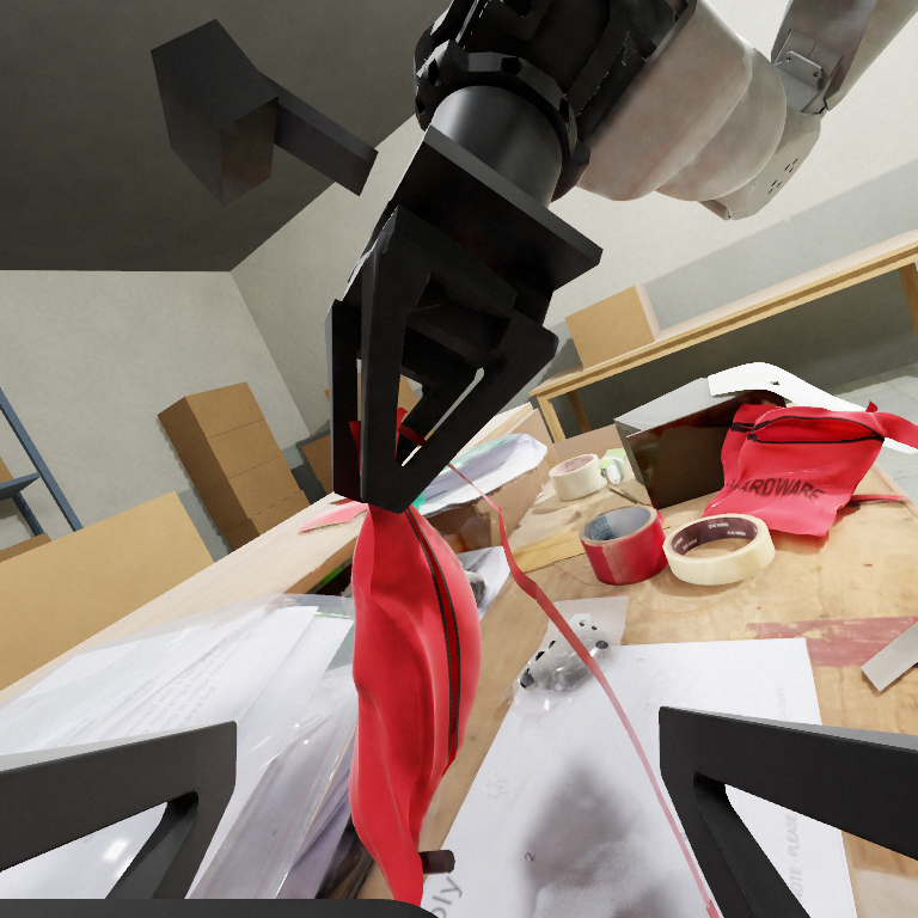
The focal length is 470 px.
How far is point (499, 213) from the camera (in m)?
0.146
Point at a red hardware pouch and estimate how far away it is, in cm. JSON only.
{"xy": [770, 487], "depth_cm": 49.5}
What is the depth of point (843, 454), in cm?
46.8
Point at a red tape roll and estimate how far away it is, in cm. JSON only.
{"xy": [622, 542], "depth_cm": 48.3}
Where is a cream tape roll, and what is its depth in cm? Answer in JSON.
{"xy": [568, 488], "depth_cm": 80.4}
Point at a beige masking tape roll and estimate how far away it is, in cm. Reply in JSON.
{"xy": [752, 526], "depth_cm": 46.6}
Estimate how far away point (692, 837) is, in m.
0.085
